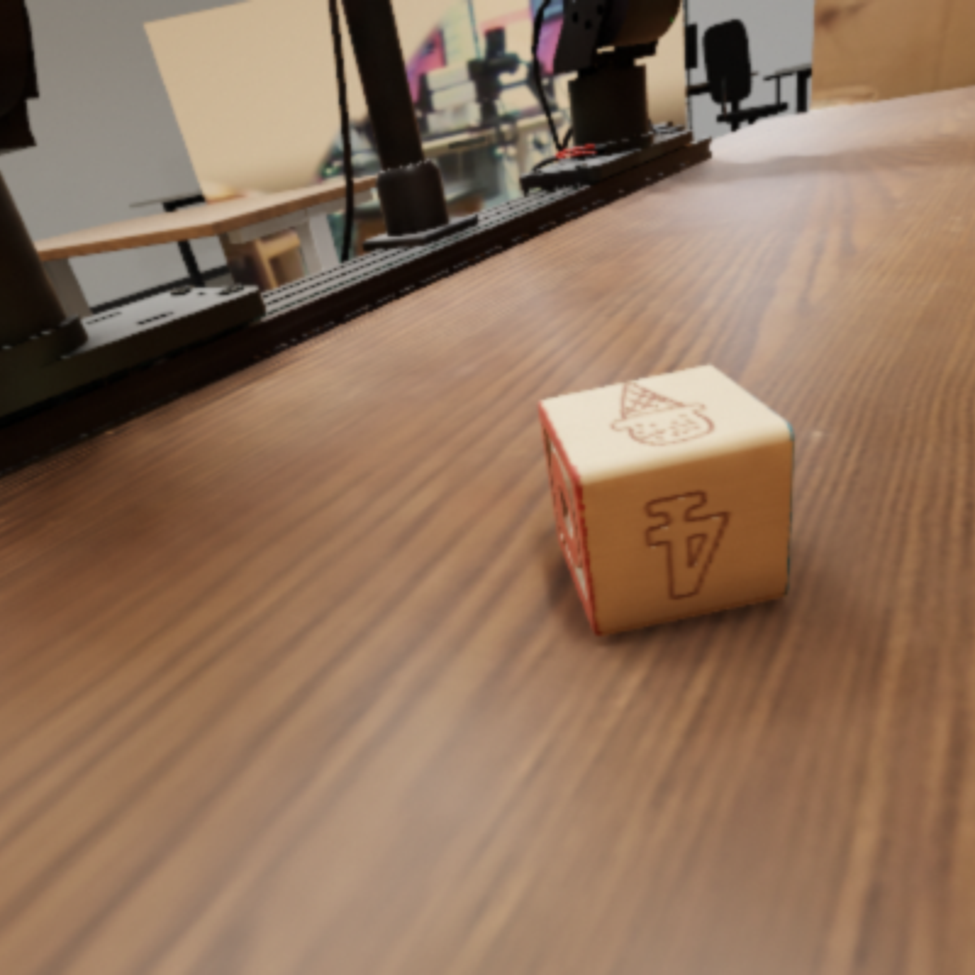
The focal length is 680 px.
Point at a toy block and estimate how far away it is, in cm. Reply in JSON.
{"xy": [691, 449], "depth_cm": 9.1}
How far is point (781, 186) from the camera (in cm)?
44.6
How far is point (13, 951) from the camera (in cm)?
7.8
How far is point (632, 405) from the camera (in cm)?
10.6
